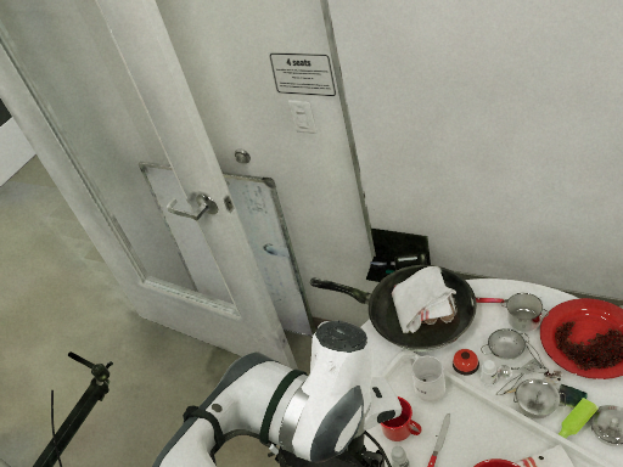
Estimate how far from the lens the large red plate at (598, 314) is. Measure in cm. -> 167
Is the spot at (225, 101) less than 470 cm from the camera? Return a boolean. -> True
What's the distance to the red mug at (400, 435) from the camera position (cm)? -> 150
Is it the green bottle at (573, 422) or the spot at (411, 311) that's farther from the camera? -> spot at (411, 311)
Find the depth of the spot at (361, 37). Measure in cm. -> 159
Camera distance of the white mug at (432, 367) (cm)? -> 161
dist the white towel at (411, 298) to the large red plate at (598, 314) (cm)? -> 51
